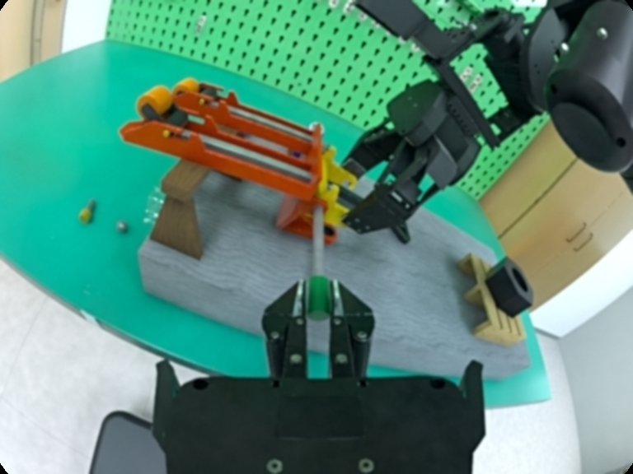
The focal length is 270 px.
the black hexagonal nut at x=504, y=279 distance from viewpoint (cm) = 33.5
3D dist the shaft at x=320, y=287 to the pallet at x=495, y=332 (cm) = 32.7
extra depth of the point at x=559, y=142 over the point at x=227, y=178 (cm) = 46.4
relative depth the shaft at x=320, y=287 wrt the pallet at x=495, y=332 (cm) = -15.1
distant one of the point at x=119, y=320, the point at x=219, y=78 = point at x=219, y=78
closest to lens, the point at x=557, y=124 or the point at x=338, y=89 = point at x=557, y=124
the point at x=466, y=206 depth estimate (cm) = 92.5
